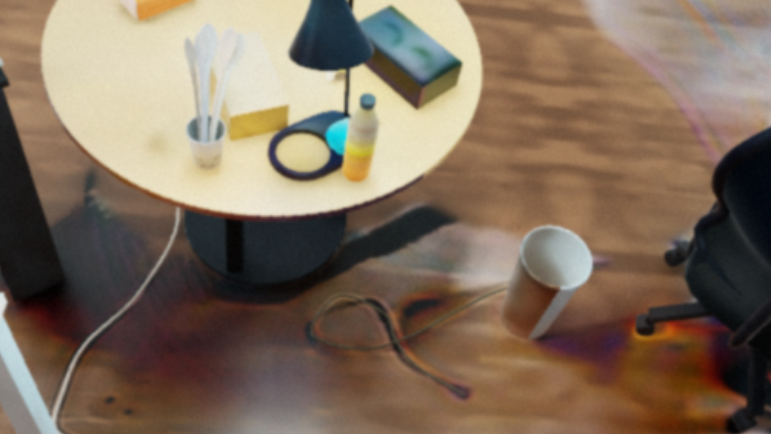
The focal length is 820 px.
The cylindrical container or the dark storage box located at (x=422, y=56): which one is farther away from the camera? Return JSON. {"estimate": "cylindrical container"}
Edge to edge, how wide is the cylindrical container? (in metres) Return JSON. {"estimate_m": 0.18}
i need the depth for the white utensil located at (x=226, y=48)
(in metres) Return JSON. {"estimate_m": 1.62}
